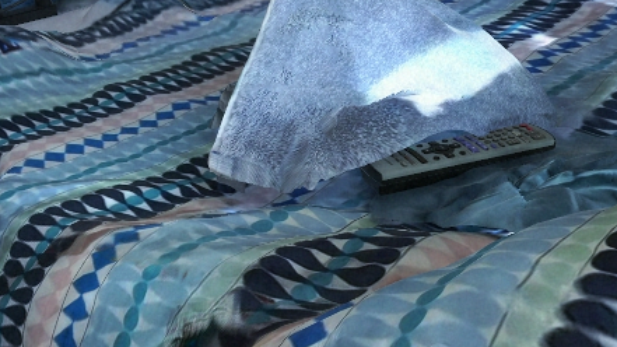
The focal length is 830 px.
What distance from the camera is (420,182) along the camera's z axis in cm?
75.4

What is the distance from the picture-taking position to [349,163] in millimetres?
735

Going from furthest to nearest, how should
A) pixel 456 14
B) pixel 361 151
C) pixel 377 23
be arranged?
1. pixel 456 14
2. pixel 377 23
3. pixel 361 151

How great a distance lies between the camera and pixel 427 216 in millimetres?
701

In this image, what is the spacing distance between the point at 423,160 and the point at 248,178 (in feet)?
0.521

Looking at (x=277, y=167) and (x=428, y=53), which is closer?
(x=277, y=167)

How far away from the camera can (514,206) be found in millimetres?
648

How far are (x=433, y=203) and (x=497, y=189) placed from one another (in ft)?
0.190

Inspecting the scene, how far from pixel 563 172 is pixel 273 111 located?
26.8 cm

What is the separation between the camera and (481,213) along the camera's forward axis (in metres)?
0.676

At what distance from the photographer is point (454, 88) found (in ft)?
2.646

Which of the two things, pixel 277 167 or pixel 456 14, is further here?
pixel 456 14

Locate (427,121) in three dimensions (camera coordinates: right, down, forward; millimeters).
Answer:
(109, -48, 758)

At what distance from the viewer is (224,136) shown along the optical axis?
2.510 feet

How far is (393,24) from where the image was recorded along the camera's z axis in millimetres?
796

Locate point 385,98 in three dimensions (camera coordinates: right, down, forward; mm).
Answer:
(70, -68, 759)
